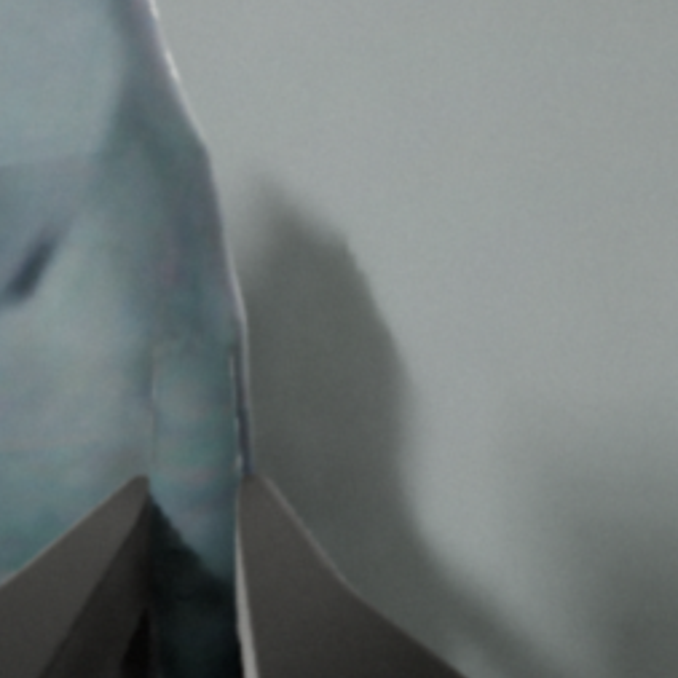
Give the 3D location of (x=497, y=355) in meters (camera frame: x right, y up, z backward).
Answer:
(0.030, -0.003, -0.182)

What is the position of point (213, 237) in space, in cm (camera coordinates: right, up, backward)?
(-1.3, 1.0, -9.5)

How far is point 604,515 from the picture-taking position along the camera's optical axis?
0.174m

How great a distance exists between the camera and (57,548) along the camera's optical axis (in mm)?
71

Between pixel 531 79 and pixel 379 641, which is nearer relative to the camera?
pixel 379 641

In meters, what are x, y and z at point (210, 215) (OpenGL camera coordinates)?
(-0.013, 0.012, -0.094)

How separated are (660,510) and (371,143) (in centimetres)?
9.1

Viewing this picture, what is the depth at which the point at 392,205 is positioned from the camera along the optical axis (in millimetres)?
190

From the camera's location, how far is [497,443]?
0.176 m

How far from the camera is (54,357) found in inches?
3.62

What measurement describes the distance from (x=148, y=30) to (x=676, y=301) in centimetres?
12.6

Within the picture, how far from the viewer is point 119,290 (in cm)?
9.2

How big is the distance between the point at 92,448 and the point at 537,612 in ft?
0.330

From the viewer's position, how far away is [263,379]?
0.176m

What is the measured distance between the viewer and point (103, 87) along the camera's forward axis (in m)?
0.093

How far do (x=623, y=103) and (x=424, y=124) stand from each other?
0.042 meters

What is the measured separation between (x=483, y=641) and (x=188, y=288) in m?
0.100

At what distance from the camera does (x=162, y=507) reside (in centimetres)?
8.8
